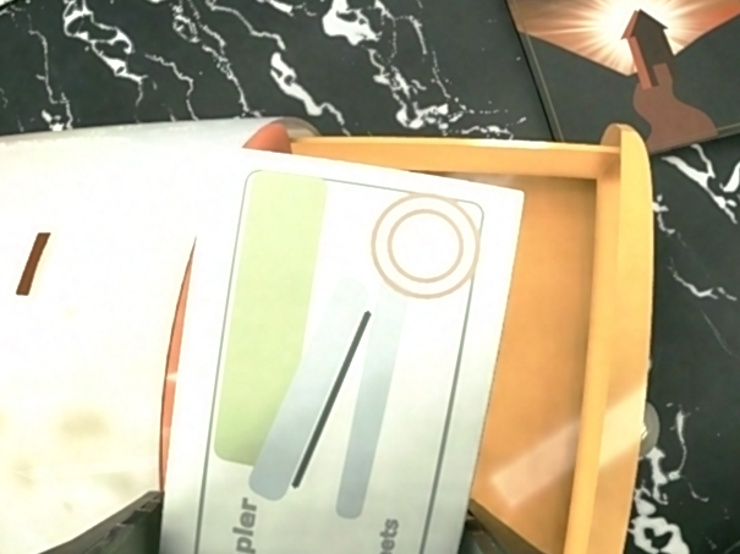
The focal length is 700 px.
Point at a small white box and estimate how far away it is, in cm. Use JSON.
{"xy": [319, 429], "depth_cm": 11.8}
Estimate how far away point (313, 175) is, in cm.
11.4
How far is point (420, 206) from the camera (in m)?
0.11
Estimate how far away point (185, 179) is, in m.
0.22
